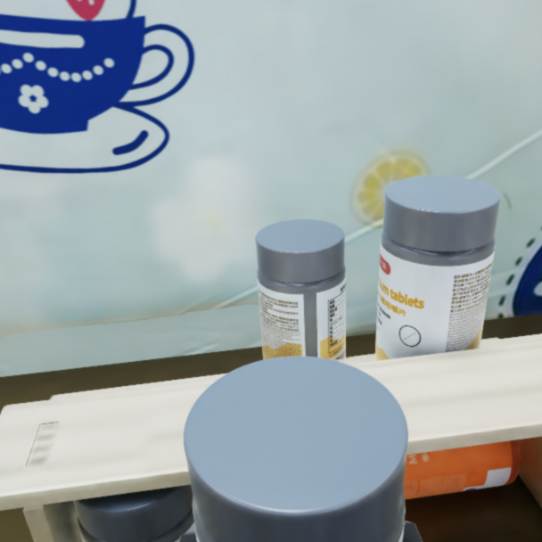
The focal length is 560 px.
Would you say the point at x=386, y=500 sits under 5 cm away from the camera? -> No
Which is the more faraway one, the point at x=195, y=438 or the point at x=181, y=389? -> point at x=181, y=389
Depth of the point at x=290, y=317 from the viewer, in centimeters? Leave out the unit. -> 31.9
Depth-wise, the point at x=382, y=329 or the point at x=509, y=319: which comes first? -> point at x=382, y=329
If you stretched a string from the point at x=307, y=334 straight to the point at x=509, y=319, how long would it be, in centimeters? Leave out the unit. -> 27.2
